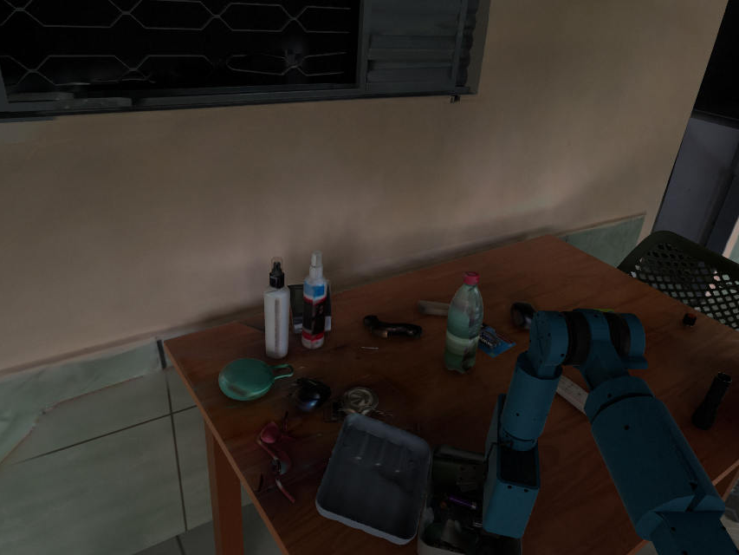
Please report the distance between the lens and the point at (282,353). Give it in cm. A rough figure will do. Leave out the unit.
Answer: 112
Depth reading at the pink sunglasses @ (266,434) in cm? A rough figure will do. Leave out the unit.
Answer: 94
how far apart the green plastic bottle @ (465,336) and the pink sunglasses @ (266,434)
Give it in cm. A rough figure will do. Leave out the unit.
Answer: 41
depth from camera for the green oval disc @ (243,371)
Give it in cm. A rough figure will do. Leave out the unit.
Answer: 102
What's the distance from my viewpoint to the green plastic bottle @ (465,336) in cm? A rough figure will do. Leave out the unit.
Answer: 108
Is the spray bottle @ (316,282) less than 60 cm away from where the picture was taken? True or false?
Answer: False.
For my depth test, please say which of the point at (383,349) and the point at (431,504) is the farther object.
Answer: point at (383,349)
